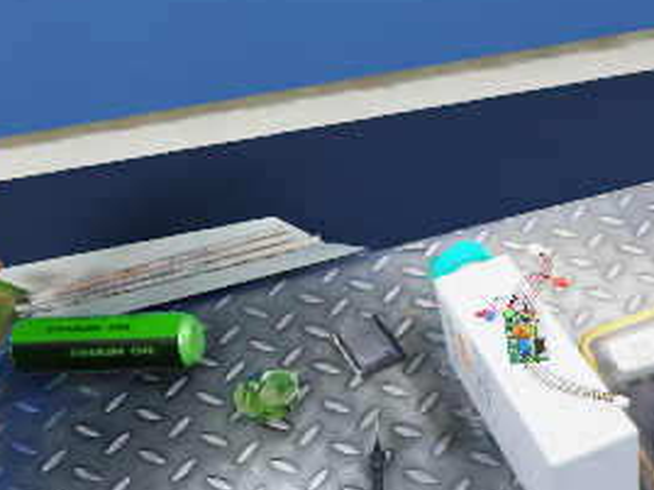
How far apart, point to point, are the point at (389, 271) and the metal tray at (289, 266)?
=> 93 mm
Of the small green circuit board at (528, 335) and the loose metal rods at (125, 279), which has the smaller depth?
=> the small green circuit board
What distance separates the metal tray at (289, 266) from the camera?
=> 939 mm
